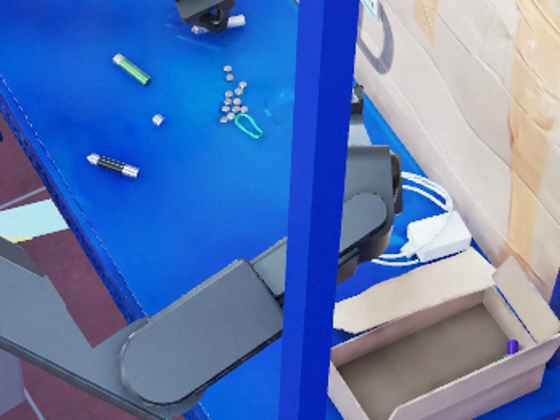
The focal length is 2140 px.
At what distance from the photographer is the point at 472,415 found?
2310mm

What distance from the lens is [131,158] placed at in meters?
2.52

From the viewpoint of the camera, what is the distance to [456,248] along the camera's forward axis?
8.011 feet

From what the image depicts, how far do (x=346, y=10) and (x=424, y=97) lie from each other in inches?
36.59

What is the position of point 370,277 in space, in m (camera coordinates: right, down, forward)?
(0.103, 0.077, 2.427)

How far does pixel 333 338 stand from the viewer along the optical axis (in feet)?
7.79

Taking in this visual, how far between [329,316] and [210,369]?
0.22 metres

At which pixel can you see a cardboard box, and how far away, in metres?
(399, 409), 2.197 metres

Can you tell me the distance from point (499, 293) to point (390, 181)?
33.6 cm

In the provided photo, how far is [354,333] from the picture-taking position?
7.585ft

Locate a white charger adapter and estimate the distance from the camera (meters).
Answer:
[457, 234], 2.436 meters

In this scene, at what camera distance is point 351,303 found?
2.34 m

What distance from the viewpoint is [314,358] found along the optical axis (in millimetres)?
1891

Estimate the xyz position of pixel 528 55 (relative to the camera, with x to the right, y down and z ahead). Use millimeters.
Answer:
(252, -157, 2173)

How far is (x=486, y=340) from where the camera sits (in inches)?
92.71
